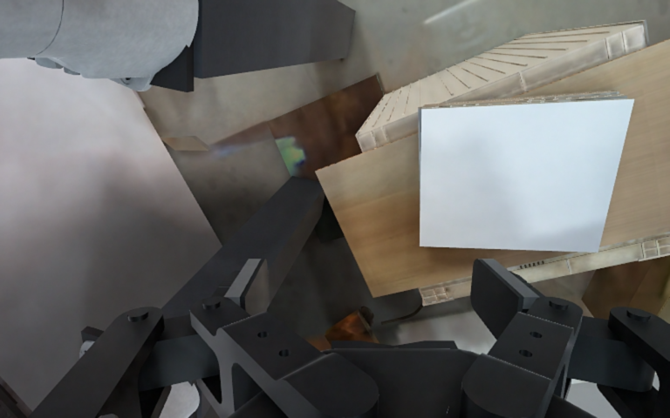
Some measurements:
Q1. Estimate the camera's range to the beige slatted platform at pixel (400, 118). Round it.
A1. 64 centimeters or so.

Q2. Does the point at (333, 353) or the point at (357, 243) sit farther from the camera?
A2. The point at (357, 243).

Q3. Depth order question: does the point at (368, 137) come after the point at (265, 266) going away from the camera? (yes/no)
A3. yes

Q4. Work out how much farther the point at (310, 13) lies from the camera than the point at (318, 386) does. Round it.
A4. The point at (310, 13) sits 66 centimeters further back.

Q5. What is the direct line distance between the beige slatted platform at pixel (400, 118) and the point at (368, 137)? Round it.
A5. 7 centimeters

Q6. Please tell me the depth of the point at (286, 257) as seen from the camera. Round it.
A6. It's 103 centimeters away.

